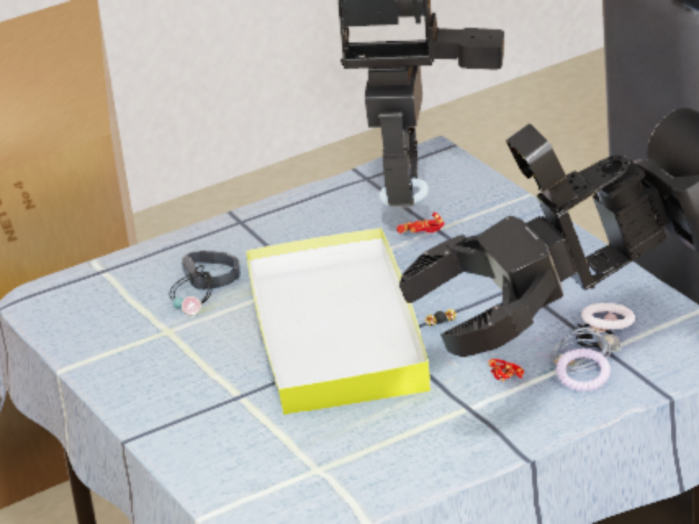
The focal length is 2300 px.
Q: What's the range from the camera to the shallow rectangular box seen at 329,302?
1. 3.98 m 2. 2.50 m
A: 2
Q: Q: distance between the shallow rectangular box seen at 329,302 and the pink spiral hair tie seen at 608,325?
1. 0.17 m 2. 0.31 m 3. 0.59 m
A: 2
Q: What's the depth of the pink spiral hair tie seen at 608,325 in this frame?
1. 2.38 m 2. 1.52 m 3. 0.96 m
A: 1
